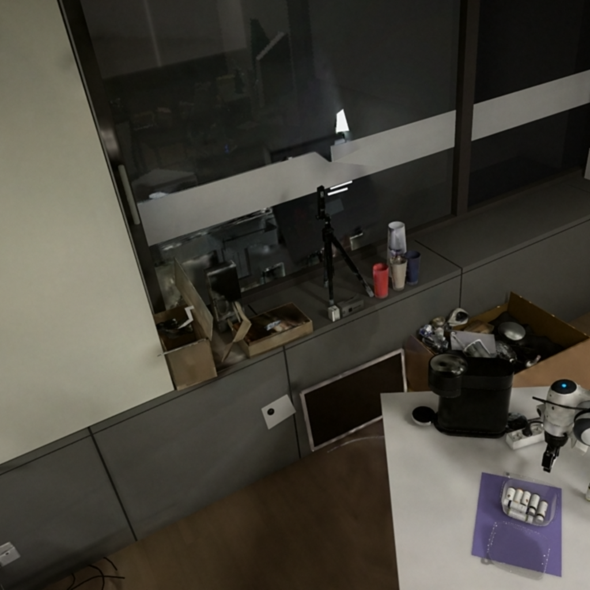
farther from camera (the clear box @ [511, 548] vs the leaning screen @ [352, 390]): the leaning screen
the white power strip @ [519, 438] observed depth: 217 centimetres
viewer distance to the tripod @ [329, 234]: 276 centimetres
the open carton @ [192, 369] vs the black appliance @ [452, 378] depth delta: 44 centimetres
